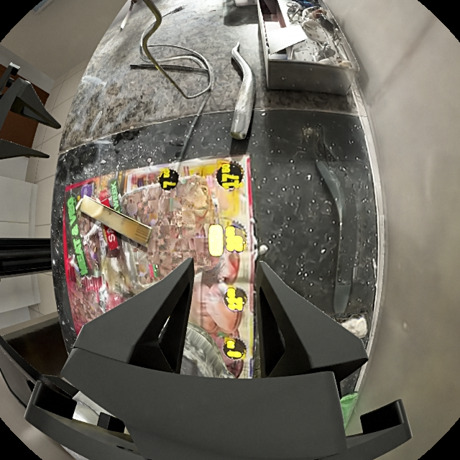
> how far to the flat white paper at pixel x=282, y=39 from the fingertips
Report lengths in mm. Tell me briefly.
About 255 mm from the flat white paper.
> Along the approach axis only, how far from the fingertips to the olive brown cord? Report lengths in mm. Tell me briefly.
50 mm or so.
> Is the gripper going to be short of the spot at pixel x=164, y=269 even after moving 170 mm in the direction it points?
No.
